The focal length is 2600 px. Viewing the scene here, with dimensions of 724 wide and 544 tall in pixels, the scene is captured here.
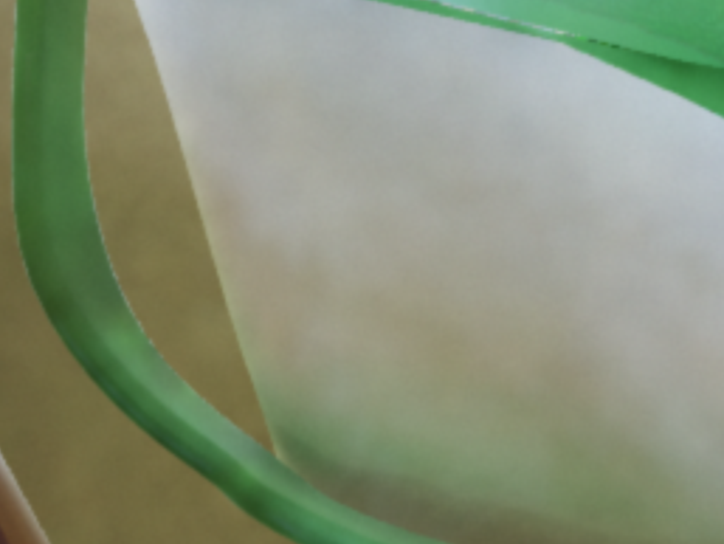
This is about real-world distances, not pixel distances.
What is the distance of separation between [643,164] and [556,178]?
0.02m

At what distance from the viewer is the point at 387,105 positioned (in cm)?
43.4

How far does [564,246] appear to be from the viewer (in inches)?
17.61

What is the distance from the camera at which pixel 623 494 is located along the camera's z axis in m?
0.49

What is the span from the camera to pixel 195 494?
24.32 inches

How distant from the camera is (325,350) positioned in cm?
48.5

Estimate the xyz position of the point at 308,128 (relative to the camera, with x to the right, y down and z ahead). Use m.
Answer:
(-0.009, -0.024, 0.442)

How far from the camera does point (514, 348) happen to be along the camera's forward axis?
1.547 ft

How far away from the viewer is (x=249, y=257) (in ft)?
1.55

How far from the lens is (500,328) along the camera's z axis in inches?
18.45

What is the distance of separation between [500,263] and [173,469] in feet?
0.62

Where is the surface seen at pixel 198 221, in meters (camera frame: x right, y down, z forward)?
(-0.043, -0.013, 0.690)

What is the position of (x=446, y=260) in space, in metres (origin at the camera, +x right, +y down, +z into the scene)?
(0.015, -0.002, 0.459)

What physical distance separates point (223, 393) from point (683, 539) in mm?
179

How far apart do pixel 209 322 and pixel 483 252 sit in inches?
8.45

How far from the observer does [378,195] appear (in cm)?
45.1
